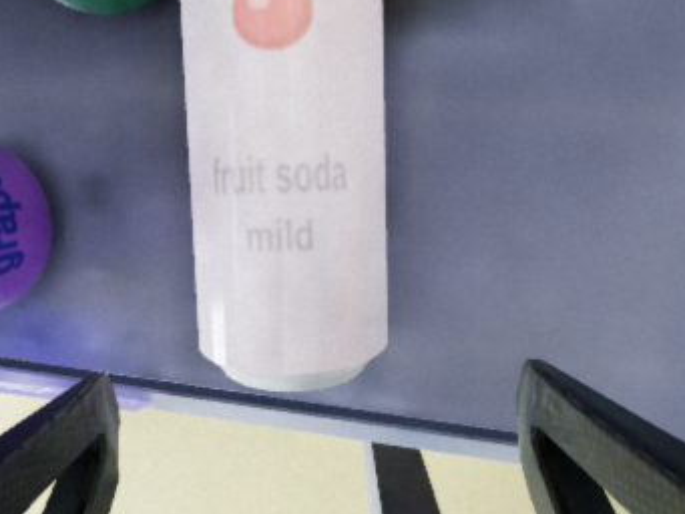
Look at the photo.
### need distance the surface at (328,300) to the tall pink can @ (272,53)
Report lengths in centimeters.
About 6 centimetres.

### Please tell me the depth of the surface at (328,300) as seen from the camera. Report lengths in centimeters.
It's 12 centimetres away.

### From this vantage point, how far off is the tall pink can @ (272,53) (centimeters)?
11 centimetres, roughly.

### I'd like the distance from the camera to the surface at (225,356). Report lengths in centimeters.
I'd say 12 centimetres.

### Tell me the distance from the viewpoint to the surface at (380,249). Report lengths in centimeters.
That's 13 centimetres.

